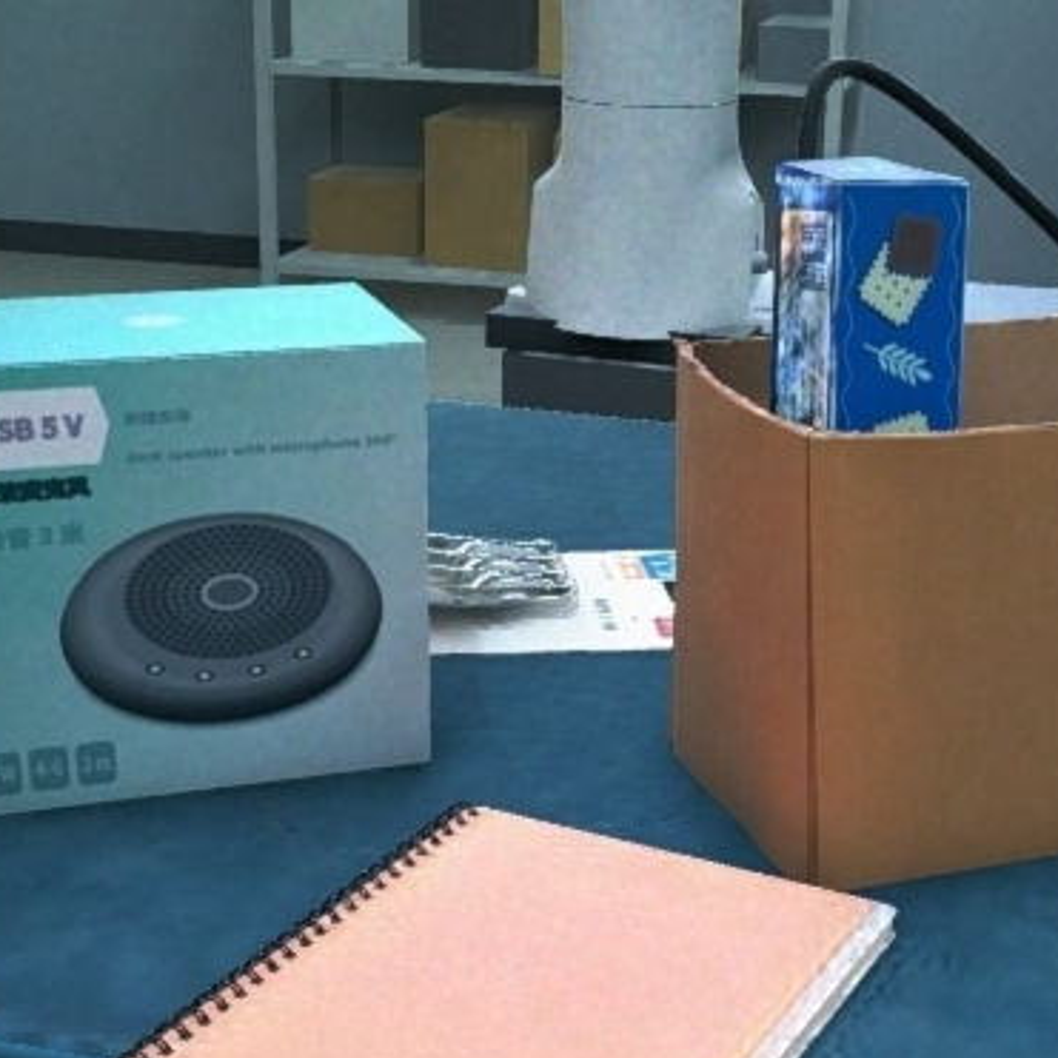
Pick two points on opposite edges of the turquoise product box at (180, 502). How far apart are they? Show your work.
Real size ≈ 17.3 cm
Opposite edges: (160, 290), (208, 789)
Size in the image = √((208 − 160)² + (789 − 290)²) = 501 px
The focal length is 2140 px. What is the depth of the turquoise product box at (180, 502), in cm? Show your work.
Depth = focal length × real size / size in the image = 2140 × 17.3 / 501 = 73.9 cm
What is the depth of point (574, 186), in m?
1.338
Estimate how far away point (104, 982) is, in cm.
61.5
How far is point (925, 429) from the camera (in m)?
0.683
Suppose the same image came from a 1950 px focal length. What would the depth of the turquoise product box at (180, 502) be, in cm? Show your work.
Depth = focal length × real size / size in the image = 1950 × 17.3 / 501 = 67.3 cm
